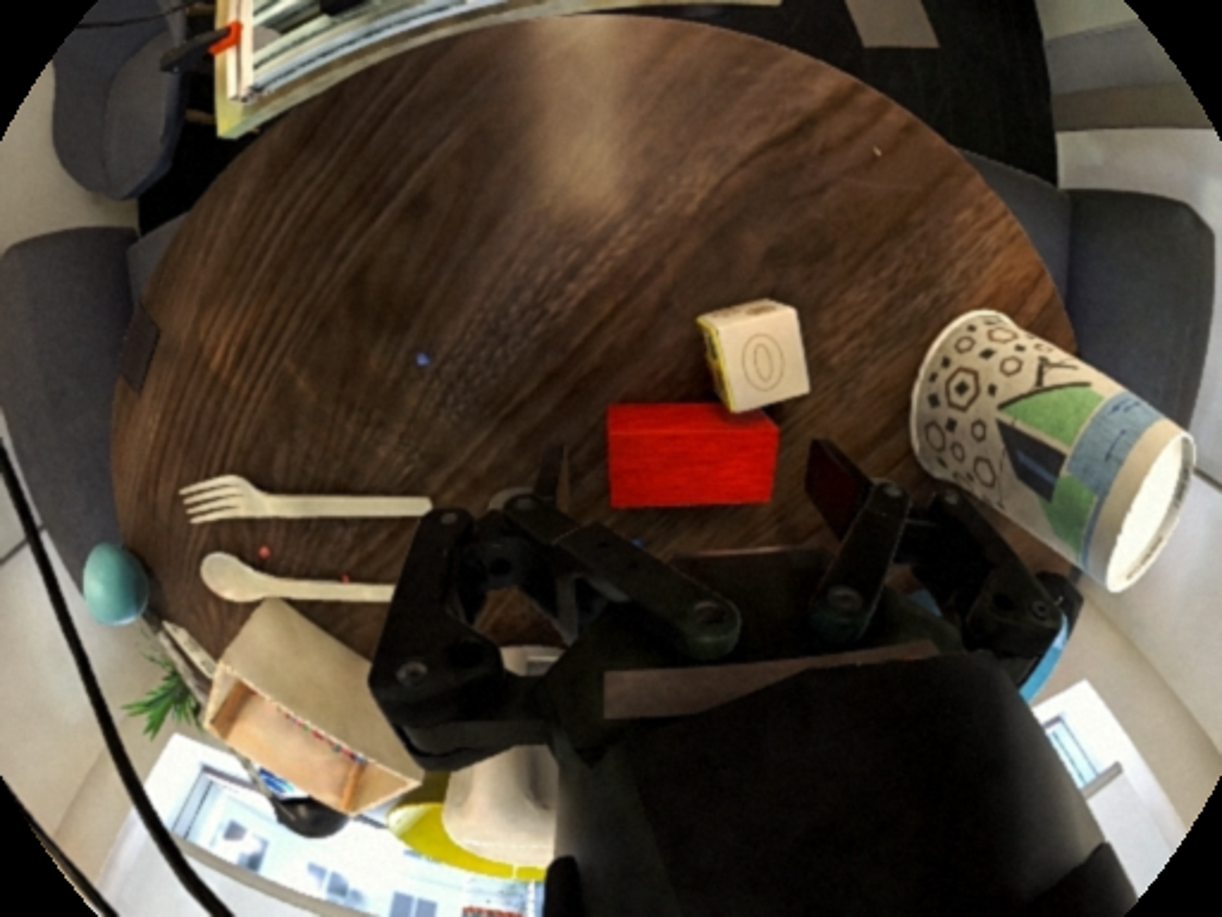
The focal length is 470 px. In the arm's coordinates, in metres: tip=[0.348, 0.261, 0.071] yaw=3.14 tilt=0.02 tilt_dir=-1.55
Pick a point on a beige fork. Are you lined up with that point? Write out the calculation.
Beige fork: pixel (332, 507)
Where the gripper would land: (679, 431)
Error right in the picture ≈ -0.158 m
Error up in the picture ≈ -0.030 m
Picture right, in the arm's axes = (cos(yaw), sin(yaw)) = (cos(3.14), sin(3.14)) = (-1.000, 0.002)
Picture up, in the arm's axes = (-sin(yaw), cos(yaw)) = (-0.002, -1.000)
Move = error right × picture right + error up × picture up = -0.158 × (-1.000, 0.002) + (-0.030) × (-0.002, -1.000) = (0.158, 0.030) m
Target = tip + move = (0.348, 0.261) + (0.158, 0.030) = (0.506, 0.291) m
Distance to move = √(0.158² + 0.030²) = 0.161 m
Lined up (within 0.02 m)? 0.161 ≥ 0.02, so no
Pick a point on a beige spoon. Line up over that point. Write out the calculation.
Beige spoon: pixel (215, 567)
Where the gripper would land: (679, 431)
Error right in the picture ≈ -0.271 m
Error up in the picture ≈ -0.076 m
Picture right, in the arm's axes = (cos(yaw), sin(yaw)) = (cos(3.14), sin(3.14)) = (-1.000, 0.002)
Picture up, in the arm's axes = (-sin(yaw), cos(yaw)) = (-0.002, -1.000)
Move = error right × picture right + error up × picture up = -0.271 × (-1.000, 0.002) + (-0.076) × (-0.002, -1.000) = (0.271, 0.075) m
Target = tip + move = (0.348, 0.261) + (0.271, 0.075) = (0.619, 0.336) m
Distance to move = √(0.271² + 0.075²) = 0.281 m
Lined up to begin with (within 0.02 m)? 0.281 ≥ 0.02, so no
